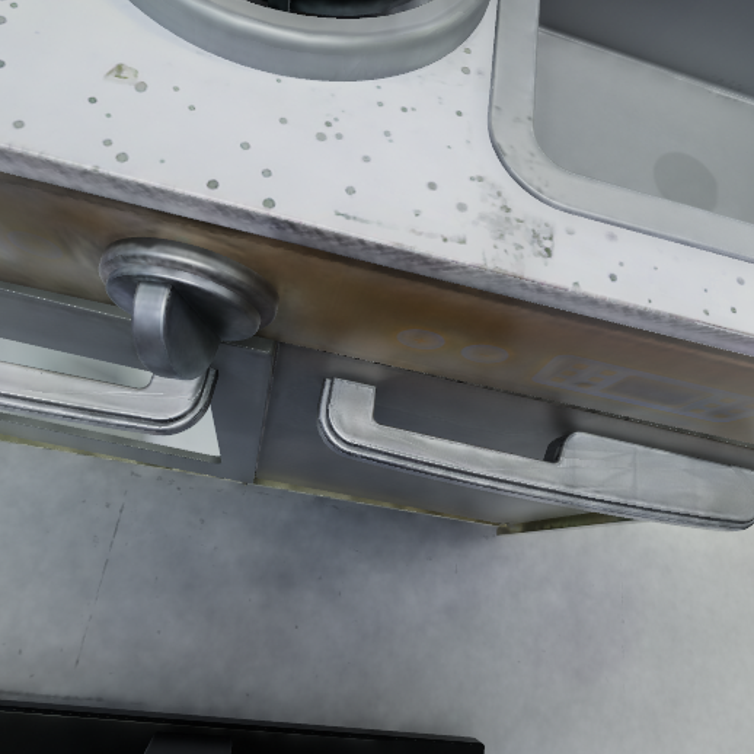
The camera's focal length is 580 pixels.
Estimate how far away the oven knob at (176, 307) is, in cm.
17.6
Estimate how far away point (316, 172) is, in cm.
15.8
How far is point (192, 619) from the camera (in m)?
0.609
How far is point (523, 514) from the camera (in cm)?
59.7
